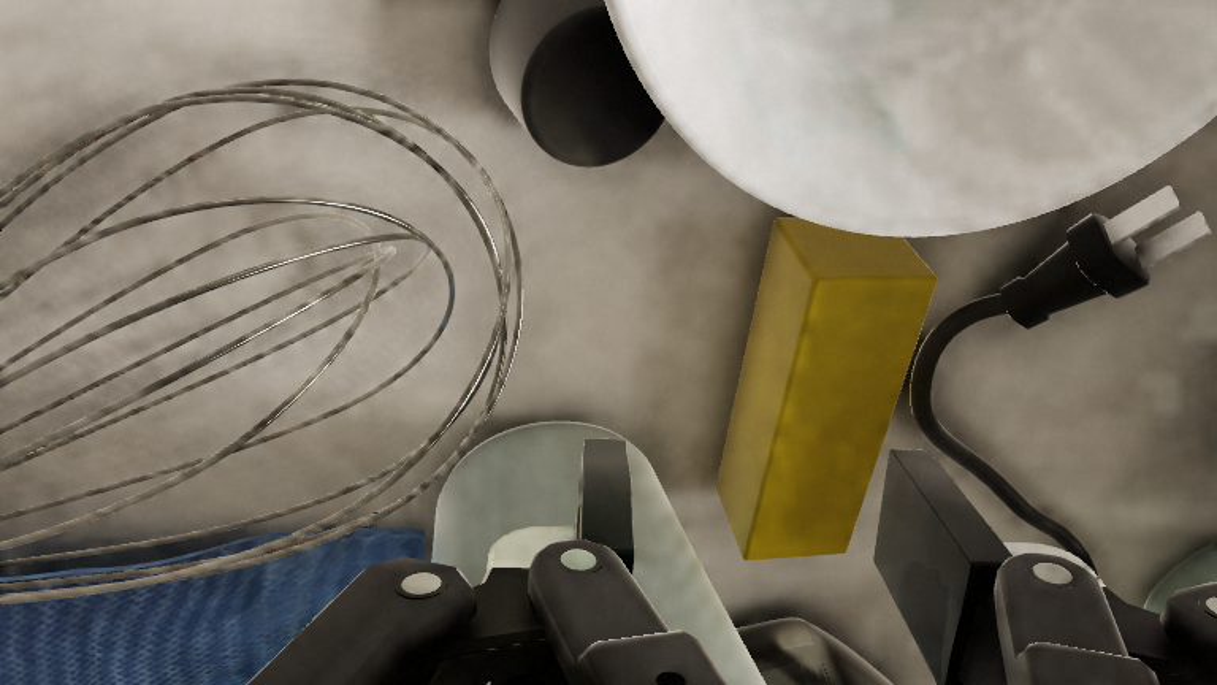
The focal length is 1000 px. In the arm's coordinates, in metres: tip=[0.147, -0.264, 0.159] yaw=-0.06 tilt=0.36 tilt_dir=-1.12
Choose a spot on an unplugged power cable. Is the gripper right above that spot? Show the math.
Unplugged power cable: pixel (1086, 267)
Where the gripper would land: (656, 276)
Offset right in the picture: about 0.091 m
Offset up in the picture: about 0.009 m
Picture right, in the arm's axes = (cos(yaw), sin(yaw)) = (cos(-0.06), sin(-0.06)) = (0.998, -0.060)
Picture up, in the arm's axes = (-sin(yaw), cos(yaw)) = (0.060, 0.998)
Move = offset right * picture right + offset up * picture up = 0.091 * (0.998, -0.060) + 0.009 * (0.060, 0.998) = (0.091, 0.004) m
New position = tip + move = (0.147, -0.264) + (0.091, 0.004) = (0.238, -0.260) m
Length of the move = sqrt(0.091^2 + 0.004^2) = 0.091 m
Lined up (within 0.02 m)? 0.091 >= 0.02, so no
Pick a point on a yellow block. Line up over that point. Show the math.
Yellow block: pixel (808, 435)
Where the gripper would land: (656, 276)
Offset right in the picture: about 0.032 m
Offset up in the picture: about -0.027 m
Picture right, in the arm's axes = (cos(yaw), sin(yaw)) = (cos(-0.06), sin(-0.06)) = (0.998, -0.060)
Picture up, in the arm's axes = (-sin(yaw), cos(yaw)) = (0.060, 0.998)
Move = offset right * picture right + offset up * picture up = 0.032 * (0.998, -0.060) + (-0.027) * (0.060, 0.998) = (0.030, -0.029) m
New position = tip + move = (0.147, -0.264) + (0.030, -0.029) = (0.177, -0.293) m
Length of the move = sqrt(0.030^2 + (-0.029)^2) = 0.042 m
Lined up to begin with (within 0.02 m)? 0.042 >= 0.02, so no
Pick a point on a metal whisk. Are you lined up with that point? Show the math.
Metal whisk: pixel (86, 138)
Where the gripper would land: (656, 276)
Offset right in the picture: about -0.102 m
Offset up in the picture: about 0.049 m
Picture right, in the arm's axes = (cos(yaw), sin(yaw)) = (cos(-0.06), sin(-0.06)) = (0.998, -0.060)
Picture up, in the arm's axes = (-sin(yaw), cos(yaw)) = (0.060, 0.998)
Move = offset right * picture right + offset up * picture up = -0.102 * (0.998, -0.060) + 0.049 * (0.060, 0.998) = (-0.099, 0.055) m
New position = tip + move = (0.147, -0.264) + (-0.099, 0.055) = (0.048, -0.209) m
Length of the move = sqrt((-0.099)^2 + 0.055^2) = 0.113 m
Lined up (within 0.02 m)? 0.113 >= 0.02, so no
